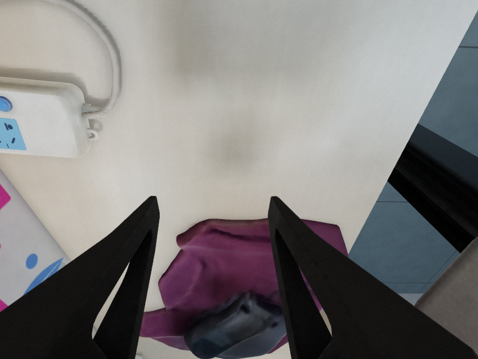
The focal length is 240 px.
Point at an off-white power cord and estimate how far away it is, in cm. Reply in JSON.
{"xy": [107, 109], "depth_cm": 22.3}
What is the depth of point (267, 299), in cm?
42.9
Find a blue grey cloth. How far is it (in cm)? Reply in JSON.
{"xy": [221, 331], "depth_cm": 42.1}
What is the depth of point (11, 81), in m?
0.207
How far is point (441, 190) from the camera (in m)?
0.418
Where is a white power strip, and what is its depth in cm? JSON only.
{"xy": [25, 114], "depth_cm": 21.2}
